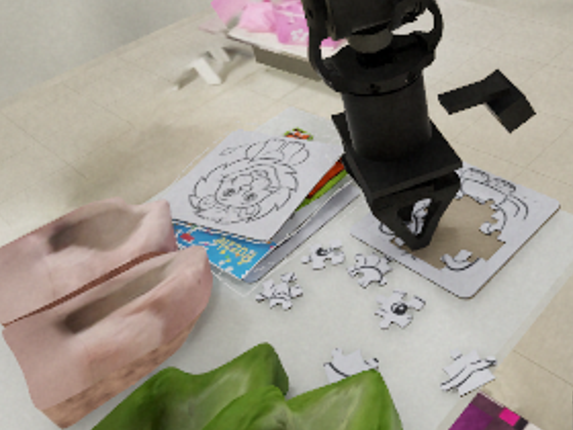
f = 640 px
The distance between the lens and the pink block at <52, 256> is 22.0 in.
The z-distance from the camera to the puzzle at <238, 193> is 23.5 in.
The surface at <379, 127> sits 16.3 in from the camera.
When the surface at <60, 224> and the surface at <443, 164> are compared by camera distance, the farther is the surface at <60, 224>.
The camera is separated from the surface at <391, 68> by 15.5 in.
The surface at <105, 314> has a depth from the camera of 19.8 in.
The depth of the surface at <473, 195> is 21.1 in.
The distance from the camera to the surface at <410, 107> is 16.0 in.
